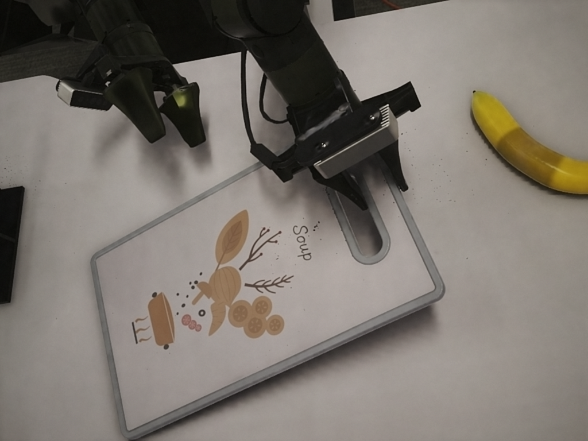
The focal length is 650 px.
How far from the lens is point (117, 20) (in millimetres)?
707

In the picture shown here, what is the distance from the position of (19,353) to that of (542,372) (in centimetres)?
56.8

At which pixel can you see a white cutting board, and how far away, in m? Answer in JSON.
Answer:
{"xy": [183, 343], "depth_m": 0.680}

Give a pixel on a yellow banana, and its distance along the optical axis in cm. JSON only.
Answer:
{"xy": [491, 118], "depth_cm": 71.8}

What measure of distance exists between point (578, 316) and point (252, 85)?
476mm

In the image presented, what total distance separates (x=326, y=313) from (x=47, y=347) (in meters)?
0.341

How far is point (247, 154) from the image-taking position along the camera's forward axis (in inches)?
31.62

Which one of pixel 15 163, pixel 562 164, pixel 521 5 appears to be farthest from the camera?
pixel 15 163

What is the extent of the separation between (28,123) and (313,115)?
0.520 metres

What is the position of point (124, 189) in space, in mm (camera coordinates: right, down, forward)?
(-213, -39, 818)

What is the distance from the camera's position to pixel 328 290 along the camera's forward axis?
2.067 ft

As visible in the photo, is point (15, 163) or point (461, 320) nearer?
point (461, 320)

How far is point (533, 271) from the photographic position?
0.672 meters

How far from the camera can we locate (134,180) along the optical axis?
820 millimetres

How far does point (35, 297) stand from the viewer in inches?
30.58

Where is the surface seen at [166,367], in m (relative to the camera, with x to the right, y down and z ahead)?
(-0.133, 0.153, 0.679)

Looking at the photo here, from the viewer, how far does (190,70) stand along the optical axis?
0.879 m

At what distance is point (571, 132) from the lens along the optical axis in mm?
730

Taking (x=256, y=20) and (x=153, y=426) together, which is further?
(x=153, y=426)
